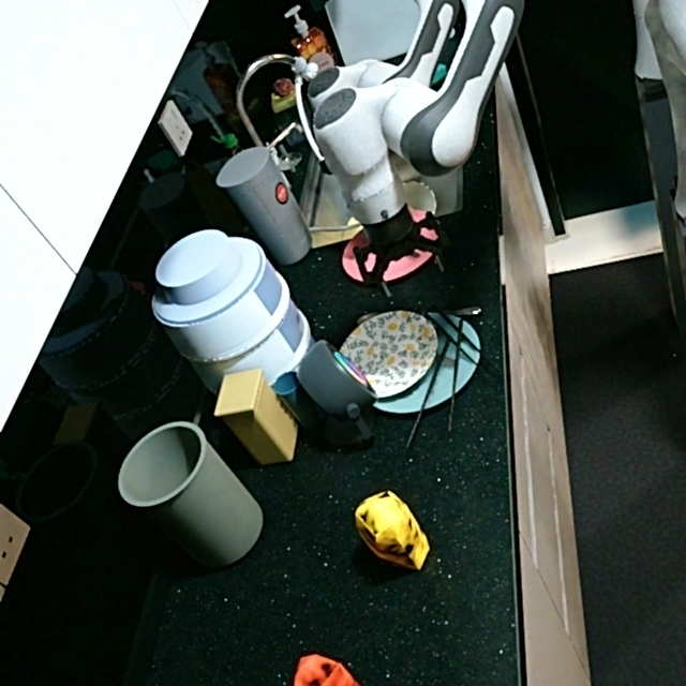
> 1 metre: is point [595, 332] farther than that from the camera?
yep
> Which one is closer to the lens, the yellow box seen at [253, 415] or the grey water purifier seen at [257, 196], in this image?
yellow box
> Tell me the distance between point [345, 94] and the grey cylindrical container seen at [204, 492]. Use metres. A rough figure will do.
0.6
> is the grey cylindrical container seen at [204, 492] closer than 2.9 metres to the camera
yep
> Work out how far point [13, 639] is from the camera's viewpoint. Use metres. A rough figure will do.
1.0
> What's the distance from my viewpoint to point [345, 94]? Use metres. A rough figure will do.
1.1
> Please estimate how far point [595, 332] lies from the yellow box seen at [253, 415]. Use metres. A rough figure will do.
1.5
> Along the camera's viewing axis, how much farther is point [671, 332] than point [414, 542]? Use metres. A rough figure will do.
1.2
